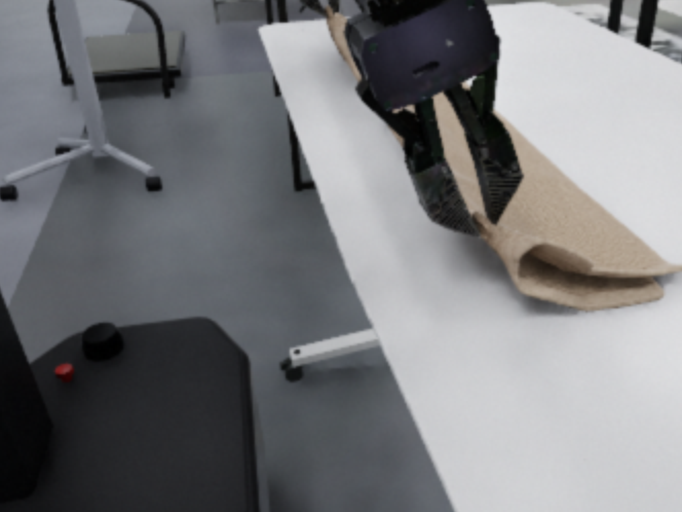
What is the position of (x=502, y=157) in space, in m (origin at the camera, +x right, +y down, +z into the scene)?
(0.107, -0.066, 0.452)

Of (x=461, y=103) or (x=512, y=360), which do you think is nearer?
(x=461, y=103)

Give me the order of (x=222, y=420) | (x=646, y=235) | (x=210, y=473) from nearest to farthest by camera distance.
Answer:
(x=646, y=235)
(x=210, y=473)
(x=222, y=420)

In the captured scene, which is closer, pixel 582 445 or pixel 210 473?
pixel 582 445

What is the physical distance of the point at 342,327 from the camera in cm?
179.0

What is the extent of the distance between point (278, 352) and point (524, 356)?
1.300 meters

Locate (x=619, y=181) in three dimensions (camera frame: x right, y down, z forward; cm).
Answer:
(27.9, -7.4, 67.4)

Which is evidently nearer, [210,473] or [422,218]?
[422,218]

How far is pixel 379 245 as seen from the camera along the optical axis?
59.6cm

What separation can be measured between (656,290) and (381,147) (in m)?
0.367

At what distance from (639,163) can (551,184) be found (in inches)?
5.10

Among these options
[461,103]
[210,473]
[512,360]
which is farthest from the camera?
[210,473]

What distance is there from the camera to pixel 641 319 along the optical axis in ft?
1.593

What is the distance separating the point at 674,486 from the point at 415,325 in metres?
0.199

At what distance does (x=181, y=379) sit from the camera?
45.38 inches

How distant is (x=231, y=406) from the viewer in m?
1.091

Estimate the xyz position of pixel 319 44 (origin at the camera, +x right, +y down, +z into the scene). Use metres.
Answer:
(-0.036, -0.358, 1.170)

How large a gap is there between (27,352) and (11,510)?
897 millimetres

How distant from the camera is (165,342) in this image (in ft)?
4.067

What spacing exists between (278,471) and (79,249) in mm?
1159

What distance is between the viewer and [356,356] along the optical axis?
1687mm

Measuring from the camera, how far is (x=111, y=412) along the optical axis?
109.9 centimetres

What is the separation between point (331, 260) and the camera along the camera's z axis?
208.1 cm
